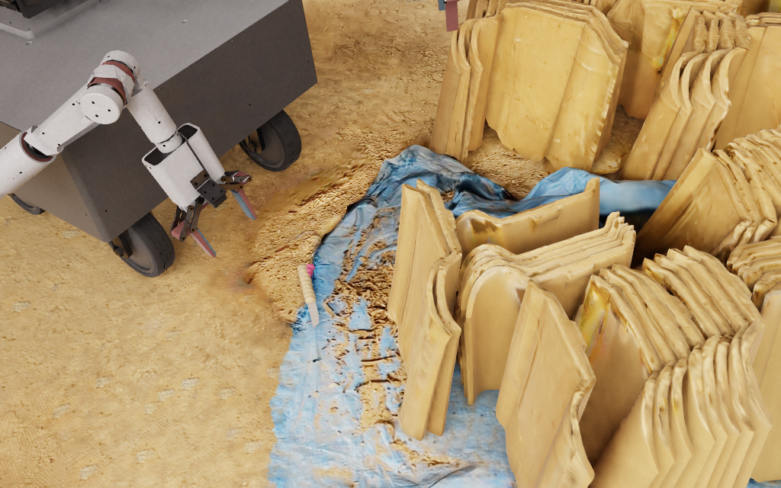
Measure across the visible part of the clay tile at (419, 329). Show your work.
Physical size: about 37.3 cm
Edges: (416, 188), (423, 437)
Size in pixels = sqrt((423 - 416)^2 + (437 - 188)^2) = 249 px
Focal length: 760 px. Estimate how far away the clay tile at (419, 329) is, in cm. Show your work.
Distance = focal length * physical size / size in pixels = 760 * 37.3 / 249 = 113.8 cm
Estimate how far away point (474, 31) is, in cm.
143.1
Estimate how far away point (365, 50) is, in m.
2.044
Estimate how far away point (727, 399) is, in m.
0.822
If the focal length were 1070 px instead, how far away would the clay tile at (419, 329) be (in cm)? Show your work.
Distance = focal length * physical size / size in pixels = 1070 * 37.3 / 249 = 160.3 cm
